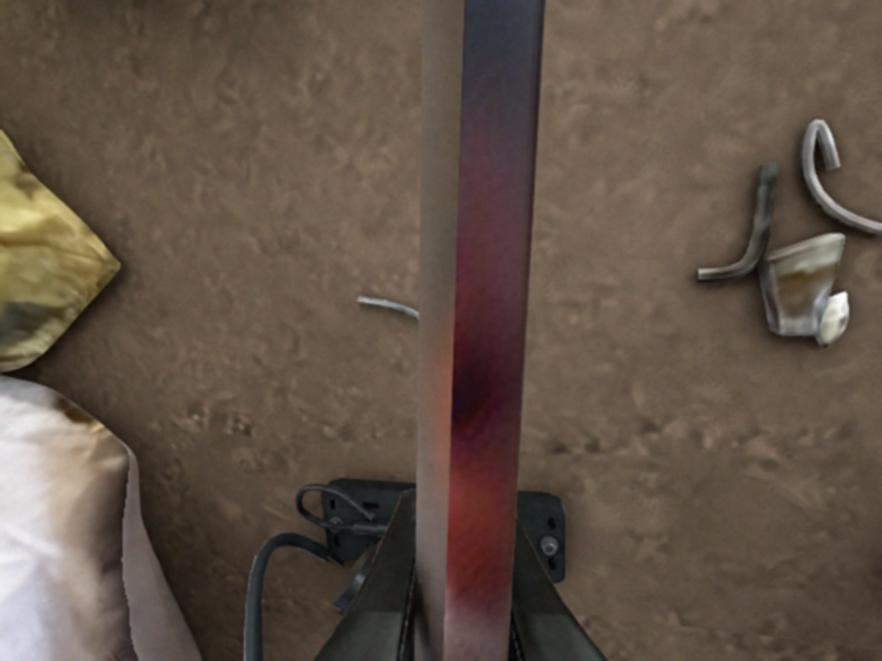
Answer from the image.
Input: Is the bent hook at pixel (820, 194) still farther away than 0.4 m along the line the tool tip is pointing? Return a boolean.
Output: False
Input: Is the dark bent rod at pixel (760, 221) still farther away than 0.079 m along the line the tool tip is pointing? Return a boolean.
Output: True
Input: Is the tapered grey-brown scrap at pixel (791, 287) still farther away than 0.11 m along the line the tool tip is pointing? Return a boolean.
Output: True
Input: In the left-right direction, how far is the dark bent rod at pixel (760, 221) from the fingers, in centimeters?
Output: Right 18.9 cm.
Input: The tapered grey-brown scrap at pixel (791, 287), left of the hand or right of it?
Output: Right.
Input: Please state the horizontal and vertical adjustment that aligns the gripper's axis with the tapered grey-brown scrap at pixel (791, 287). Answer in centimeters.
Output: Right 20.7 cm, then down 2.2 cm.
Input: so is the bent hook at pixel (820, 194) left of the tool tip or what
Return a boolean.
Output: False
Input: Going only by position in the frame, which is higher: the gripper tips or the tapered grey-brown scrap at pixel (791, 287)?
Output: The tapered grey-brown scrap at pixel (791, 287).
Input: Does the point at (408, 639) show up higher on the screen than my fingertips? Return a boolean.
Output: False.
